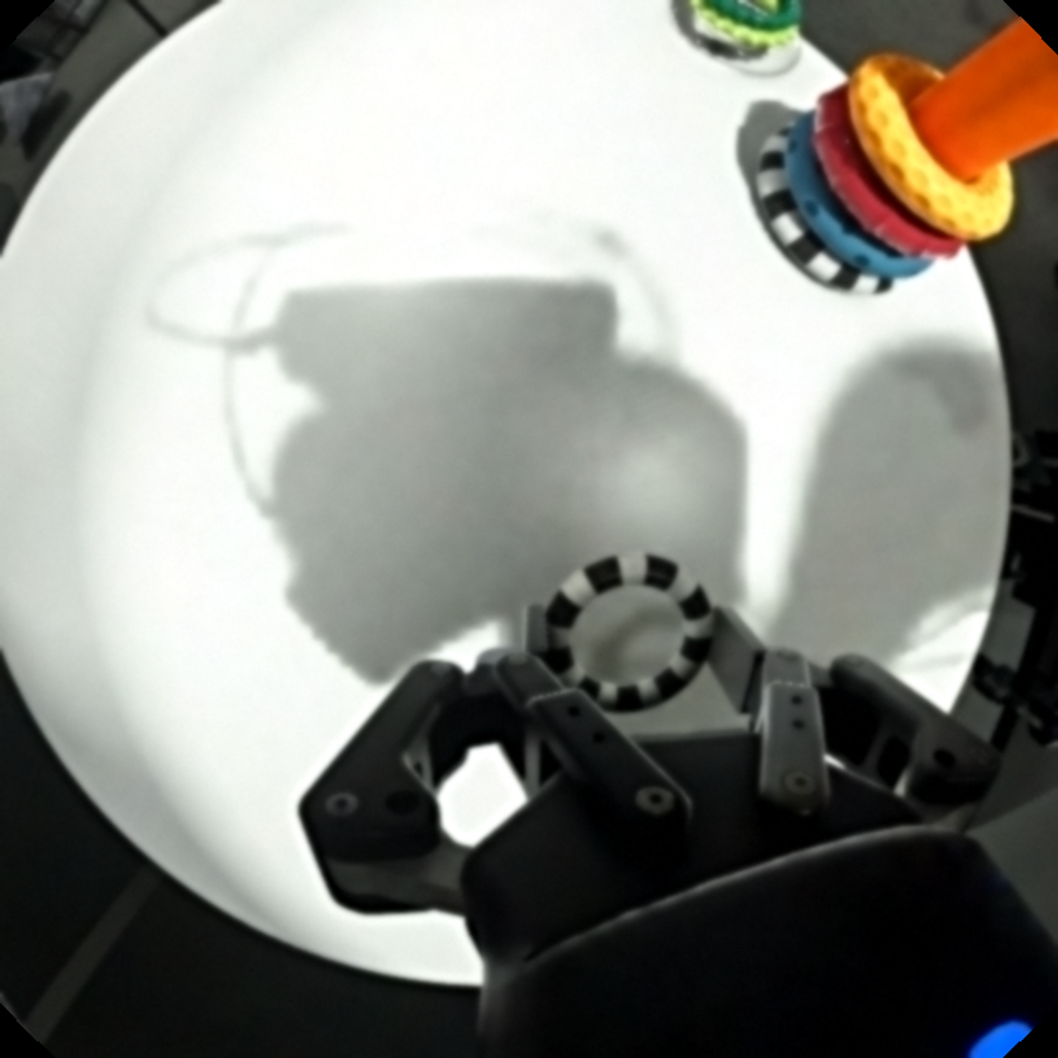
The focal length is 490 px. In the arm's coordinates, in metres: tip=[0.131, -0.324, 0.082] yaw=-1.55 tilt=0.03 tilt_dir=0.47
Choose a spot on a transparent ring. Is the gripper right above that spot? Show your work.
Transparent ring: at (721, 52)
Where the gripper would land: (603, 566)
Offset right in the picture ~ 0.063 m
Offset up in the picture ~ 0.290 m
Picture right, in the arm's axes = (cos(yaw), sin(yaw)) = (cos(-1.55), sin(-1.55)) = (0.021, -1.000)
Picture up, in the arm's axes = (-sin(yaw), cos(yaw)) = (1.000, 0.021)
Move = offset right * picture right + offset up * picture up = 0.063 * (0.021, -1.000) + 0.290 * (1.000, 0.021) = (0.291, -0.057) m
New position = tip + move = (0.131, -0.324) + (0.291, -0.057) = (0.422, -0.381) m
Length of the move = sqrt(0.291**2 + (-0.057)**2) = 0.297 m
Lined up (within 0.02 m)? 0.297 >= 0.02, so no
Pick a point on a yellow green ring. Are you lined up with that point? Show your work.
Yellow green ring: at (721, 20)
Where the gripper would land: (603, 566)
Offset right in the picture ~ 0.061 m
Offset up in the picture ~ 0.306 m
Picture right, in the arm's axes = (cos(yaw), sin(yaw)) = (cos(-1.55), sin(-1.55)) = (0.021, -1.000)
Picture up, in the arm's axes = (-sin(yaw), cos(yaw)) = (1.000, 0.021)
Move = offset right * picture right + offset up * picture up = 0.061 * (0.021, -1.000) + 0.306 * (1.000, 0.021) = (0.307, -0.055) m
New position = tip + move = (0.131, -0.324) + (0.307, -0.055) = (0.438, -0.379) m
Length of the move = sqrt(0.307**2 + (-0.055)**2) = 0.312 m
Lined up (within 0.02 m)? 0.312 >= 0.02, so no
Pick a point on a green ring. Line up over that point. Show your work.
Green ring: at (751, 22)
Where the gripper would land: (603, 566)
Offset right in the picture ~ 0.075 m
Offset up in the picture ~ 0.300 m
Picture right, in the arm's axes = (cos(yaw), sin(yaw)) = (cos(-1.55), sin(-1.55)) = (0.021, -1.000)
Picture up, in the arm's axes = (-sin(yaw), cos(yaw)) = (1.000, 0.021)
Move = offset right * picture right + offset up * picture up = 0.075 * (0.021, -1.000) + 0.300 * (1.000, 0.021) = (0.302, -0.069) m
New position = tip + move = (0.131, -0.324) + (0.302, -0.069) = (0.433, -0.393) m
Length of the move = sqrt(0.302**2 + (-0.069)**2) = 0.310 m
Lined up already (within 0.02 m)? 0.310 >= 0.02, so no
